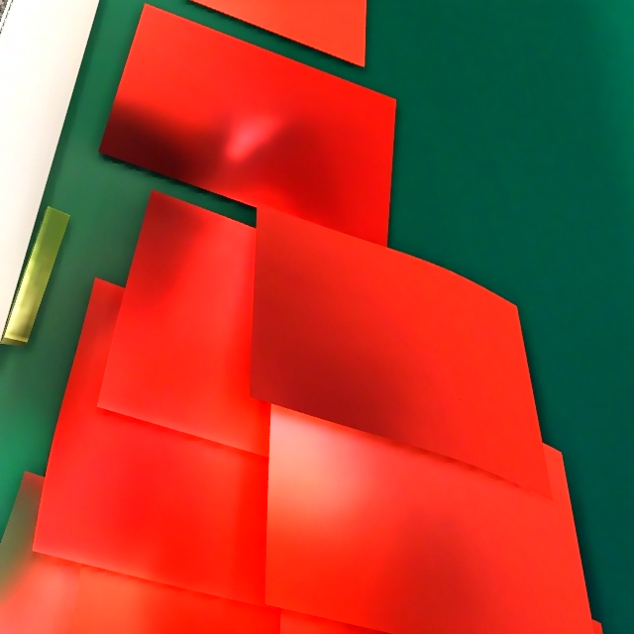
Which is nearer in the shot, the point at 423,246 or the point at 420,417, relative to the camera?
the point at 420,417

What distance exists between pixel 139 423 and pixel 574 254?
1.605 feet

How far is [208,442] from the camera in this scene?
65.6 cm

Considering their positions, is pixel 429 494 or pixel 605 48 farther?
pixel 605 48

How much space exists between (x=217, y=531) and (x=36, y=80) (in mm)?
350

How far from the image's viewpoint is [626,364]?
94.6 centimetres

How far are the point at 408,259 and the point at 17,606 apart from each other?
392 millimetres

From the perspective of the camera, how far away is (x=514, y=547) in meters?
0.692

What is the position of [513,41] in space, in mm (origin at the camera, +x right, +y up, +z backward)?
(198, 278, -1148)

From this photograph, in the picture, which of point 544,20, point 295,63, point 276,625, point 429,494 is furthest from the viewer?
point 544,20

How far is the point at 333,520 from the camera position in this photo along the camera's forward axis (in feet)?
2.116

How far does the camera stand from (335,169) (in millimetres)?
870

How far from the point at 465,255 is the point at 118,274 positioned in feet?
0.958

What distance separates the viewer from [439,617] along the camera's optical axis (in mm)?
629

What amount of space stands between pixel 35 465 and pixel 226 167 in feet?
0.946

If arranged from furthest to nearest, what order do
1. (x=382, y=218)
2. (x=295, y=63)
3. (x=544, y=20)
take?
(x=544, y=20), (x=295, y=63), (x=382, y=218)

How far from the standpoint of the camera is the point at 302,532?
631mm

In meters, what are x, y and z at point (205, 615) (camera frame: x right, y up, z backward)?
(-0.057, -0.153, -0.586)

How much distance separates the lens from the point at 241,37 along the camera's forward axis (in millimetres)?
929

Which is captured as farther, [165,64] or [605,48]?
[605,48]

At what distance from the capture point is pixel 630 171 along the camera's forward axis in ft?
3.769

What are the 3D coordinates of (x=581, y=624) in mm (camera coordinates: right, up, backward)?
(159, -185, -686)

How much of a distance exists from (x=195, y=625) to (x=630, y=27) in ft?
3.374
